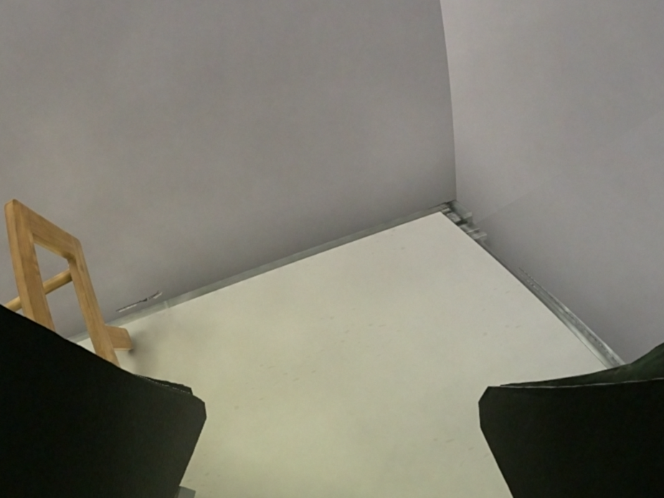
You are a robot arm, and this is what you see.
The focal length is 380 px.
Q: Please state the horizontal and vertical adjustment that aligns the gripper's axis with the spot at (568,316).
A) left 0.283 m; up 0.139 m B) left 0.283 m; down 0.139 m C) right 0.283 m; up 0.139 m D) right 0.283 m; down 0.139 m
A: D
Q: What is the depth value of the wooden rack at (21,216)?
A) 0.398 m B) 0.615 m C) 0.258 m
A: C
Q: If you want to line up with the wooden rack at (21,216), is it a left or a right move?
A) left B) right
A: A
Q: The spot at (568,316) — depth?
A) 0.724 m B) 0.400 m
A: B
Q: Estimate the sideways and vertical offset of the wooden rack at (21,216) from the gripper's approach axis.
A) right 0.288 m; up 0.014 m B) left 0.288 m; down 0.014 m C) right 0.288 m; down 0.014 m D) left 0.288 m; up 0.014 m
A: D
